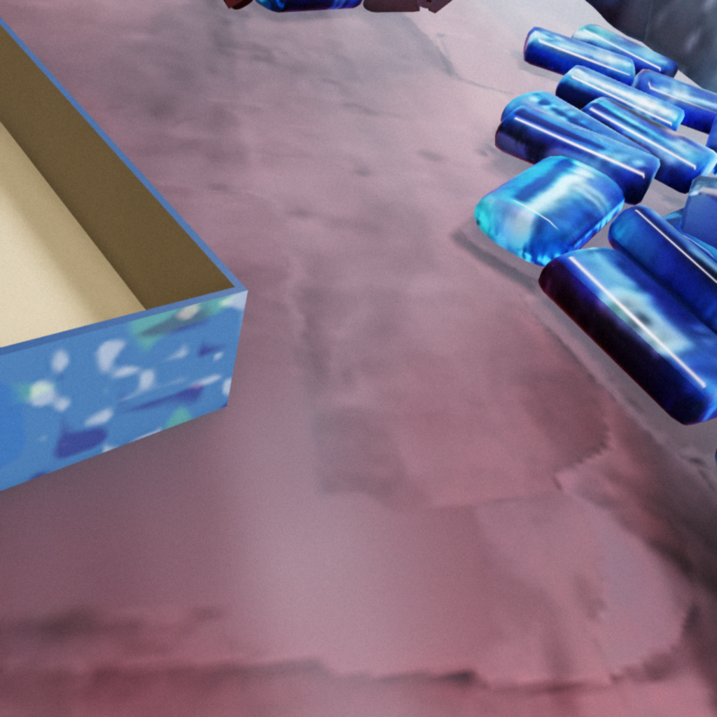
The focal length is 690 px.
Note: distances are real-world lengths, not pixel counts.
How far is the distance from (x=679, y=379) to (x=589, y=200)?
0.088 metres

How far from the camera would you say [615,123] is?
31.6 centimetres

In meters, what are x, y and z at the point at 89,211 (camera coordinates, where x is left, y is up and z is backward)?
(0.069, 0.038, -0.177)

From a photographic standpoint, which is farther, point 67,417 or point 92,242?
point 92,242

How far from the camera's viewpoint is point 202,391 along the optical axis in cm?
14.4

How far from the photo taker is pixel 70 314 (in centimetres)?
16.0

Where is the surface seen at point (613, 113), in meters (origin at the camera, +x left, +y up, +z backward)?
(-0.119, 0.114, -0.321)

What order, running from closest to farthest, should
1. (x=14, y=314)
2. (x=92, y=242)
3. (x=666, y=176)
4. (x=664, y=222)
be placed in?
(x=14, y=314) → (x=92, y=242) → (x=664, y=222) → (x=666, y=176)

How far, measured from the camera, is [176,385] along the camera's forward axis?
0.449 ft

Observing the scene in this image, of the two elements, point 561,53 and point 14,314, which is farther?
point 561,53

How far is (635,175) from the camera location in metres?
0.261

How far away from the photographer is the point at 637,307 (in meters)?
0.196

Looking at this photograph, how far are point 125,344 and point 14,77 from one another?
0.385ft

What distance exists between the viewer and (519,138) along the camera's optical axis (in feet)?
0.893

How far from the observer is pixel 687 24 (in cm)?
46.7

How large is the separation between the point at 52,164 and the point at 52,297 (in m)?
0.047

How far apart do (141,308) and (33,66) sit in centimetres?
7.1
